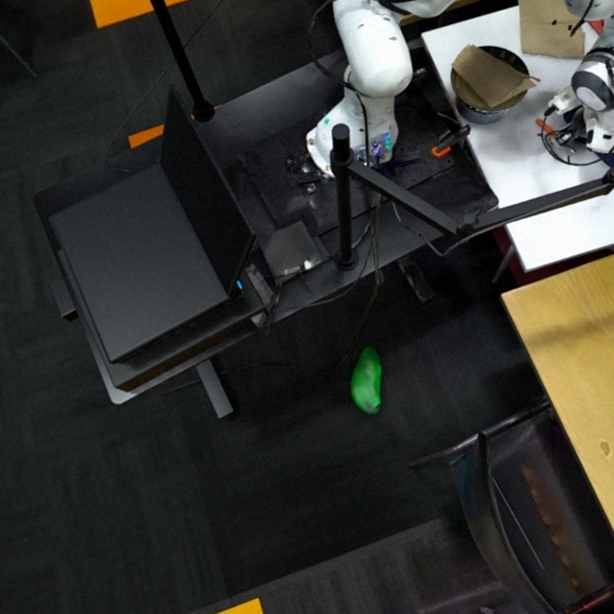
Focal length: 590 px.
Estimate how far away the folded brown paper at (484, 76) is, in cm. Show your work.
Physical span ≈ 18.4 cm
Edges: (454, 61), (517, 94)
Apparent span = √((517 − 454)² + (94 − 61)²) = 71 px
Distance from the camera = focal length × physical span / apparent span = 590 × 18.4 / 71 = 152.9 cm
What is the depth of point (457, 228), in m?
0.85
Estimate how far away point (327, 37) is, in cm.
261.2
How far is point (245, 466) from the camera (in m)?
2.02
